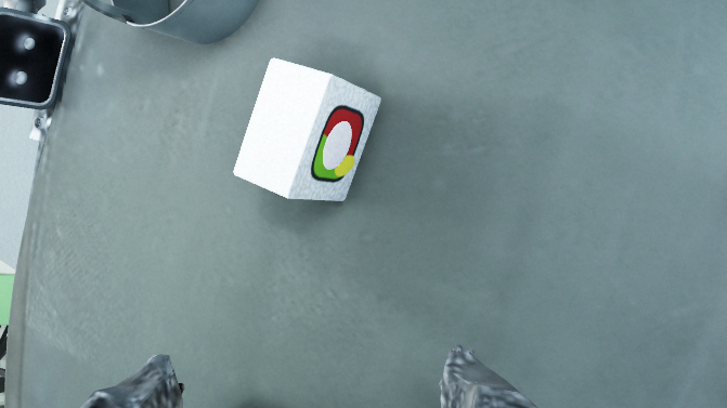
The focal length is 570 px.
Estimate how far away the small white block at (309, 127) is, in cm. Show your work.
Actual span ≈ 3.7 cm
Edges: (286, 198), (327, 73)
Span in the image = √((327 - 286)² + (198 - 73)²) = 132 px
Depth = focal length × actual span / span in the image = 570 × 3.7 / 132 = 16.0 cm
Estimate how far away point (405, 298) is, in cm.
18.8
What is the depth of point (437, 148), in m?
0.18
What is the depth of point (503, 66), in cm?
16.5
